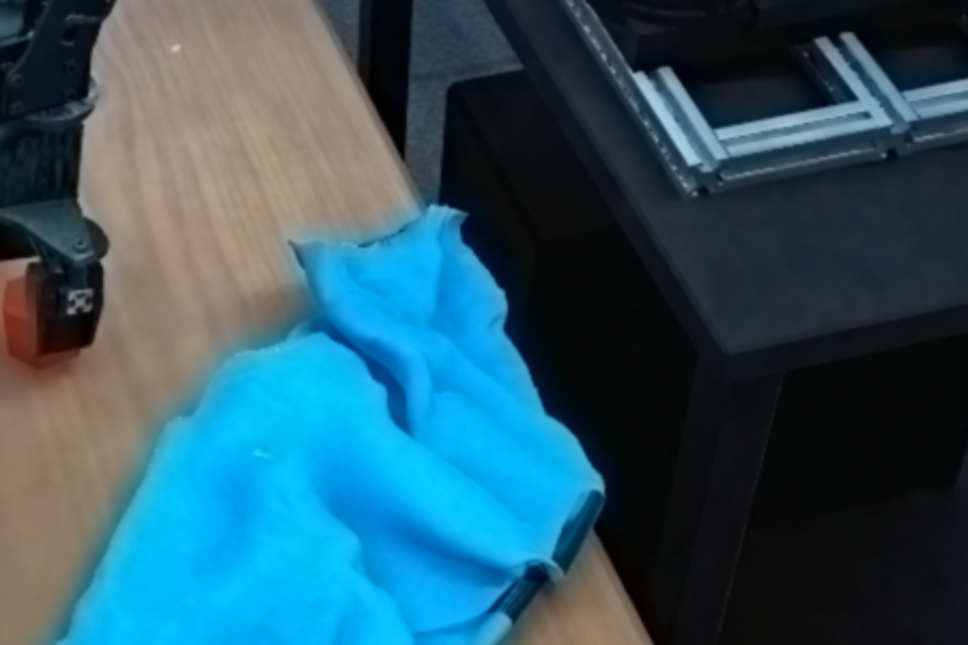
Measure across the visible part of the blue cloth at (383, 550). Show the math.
Physical size ≈ 14.5 cm
Edge pixels: (179, 417), (507, 631)
Size in the image = √((507 − 179)² + (631 − 417)²) = 392 px
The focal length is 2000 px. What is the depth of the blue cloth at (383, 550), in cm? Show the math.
Depth = focal length × physical size ÷ size in the image = 2000 × 14.5 ÷ 392 = 74.0 cm
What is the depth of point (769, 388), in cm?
85.7
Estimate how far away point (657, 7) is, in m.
0.900
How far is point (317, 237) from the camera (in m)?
0.876
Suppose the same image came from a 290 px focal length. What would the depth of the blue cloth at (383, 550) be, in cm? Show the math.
Depth = focal length × physical size ÷ size in the image = 290 × 14.5 ÷ 392 = 10.7 cm
